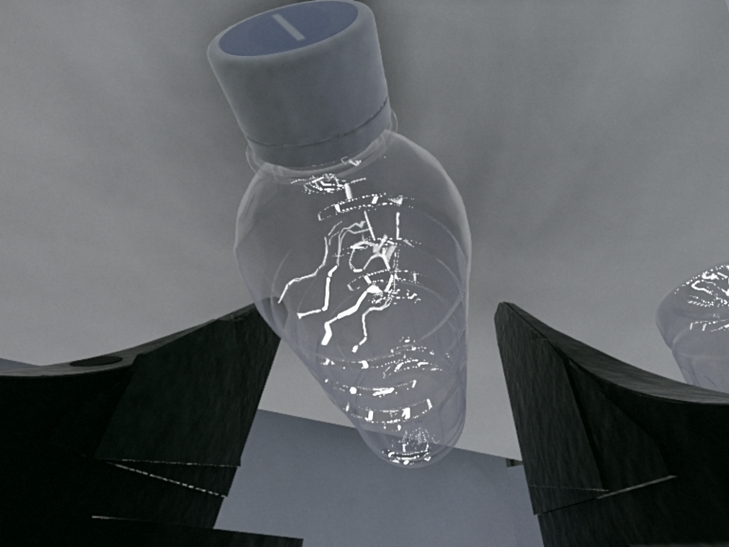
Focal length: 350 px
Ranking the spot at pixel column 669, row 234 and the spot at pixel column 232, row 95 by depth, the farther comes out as the spot at pixel column 669, row 234.
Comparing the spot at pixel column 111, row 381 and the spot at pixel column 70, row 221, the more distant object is the spot at pixel column 70, row 221.
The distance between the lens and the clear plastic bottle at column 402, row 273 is 7.5 centimeters.
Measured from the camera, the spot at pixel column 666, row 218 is 12.4 centimeters away.
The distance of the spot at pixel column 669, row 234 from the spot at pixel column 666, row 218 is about 1.0 centimeters.
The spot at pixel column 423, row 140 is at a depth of 11.2 centimeters.
